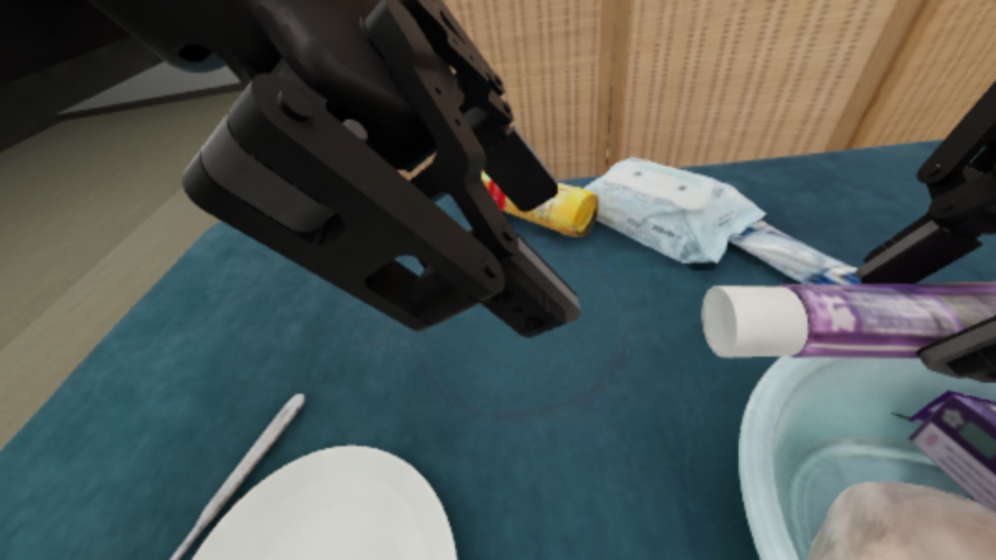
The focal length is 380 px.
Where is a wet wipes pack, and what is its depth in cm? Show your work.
Position in the image: (694, 223)
Opposite edges: (601, 177), (730, 235)
Size in the image = sqrt((730 - 601)^2 + (235 - 177)^2) = 141 px
True size: about 15.8 cm
Distance = focal length * true size / size in the image = 380 * 15.8 / 141 = 42.6 cm
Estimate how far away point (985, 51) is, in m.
0.717
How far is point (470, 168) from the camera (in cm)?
9.4
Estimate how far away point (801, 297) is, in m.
0.170
